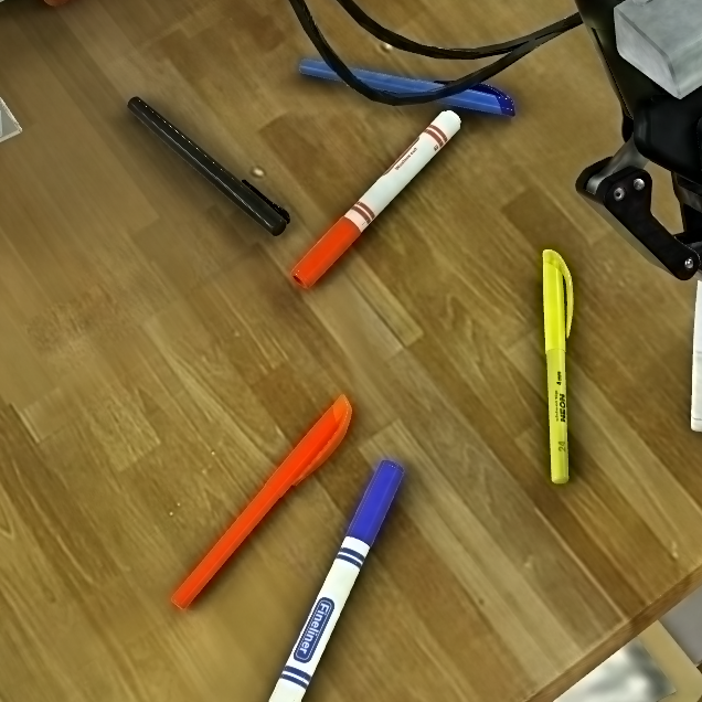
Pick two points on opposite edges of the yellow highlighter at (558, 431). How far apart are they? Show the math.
True size ≈ 7.6 cm
Opposite edges: (555, 348), (560, 483)
Apparent size = √((560 − 555)² + (483 − 348)²) = 135 px
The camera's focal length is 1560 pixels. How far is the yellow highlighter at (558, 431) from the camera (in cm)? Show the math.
Depth = focal length × true size ÷ apparent size = 1560 × 7.6 ÷ 135 = 87.8 cm
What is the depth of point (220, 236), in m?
0.901
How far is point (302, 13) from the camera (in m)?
0.561
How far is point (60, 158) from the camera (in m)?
0.935
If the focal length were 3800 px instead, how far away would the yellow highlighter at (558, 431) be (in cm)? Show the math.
Depth = focal length × true size ÷ apparent size = 3800 × 7.6 ÷ 135 = 213.9 cm
